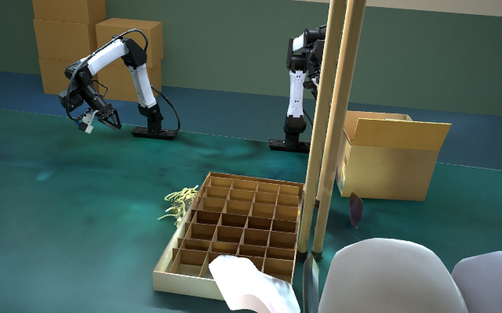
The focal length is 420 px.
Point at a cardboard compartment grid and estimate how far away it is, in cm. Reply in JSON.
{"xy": [242, 199], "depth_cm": 144.6}
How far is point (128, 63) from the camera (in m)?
1.702
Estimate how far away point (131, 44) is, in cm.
160.5
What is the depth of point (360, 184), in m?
1.532
